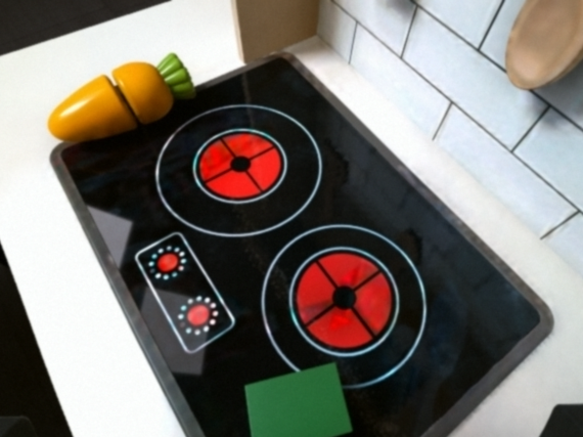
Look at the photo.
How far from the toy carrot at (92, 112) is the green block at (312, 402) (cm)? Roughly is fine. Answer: Roughly 21 cm.
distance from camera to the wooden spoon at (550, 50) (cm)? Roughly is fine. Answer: Roughly 15 cm.
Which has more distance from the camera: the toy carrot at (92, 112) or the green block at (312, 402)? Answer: The toy carrot.
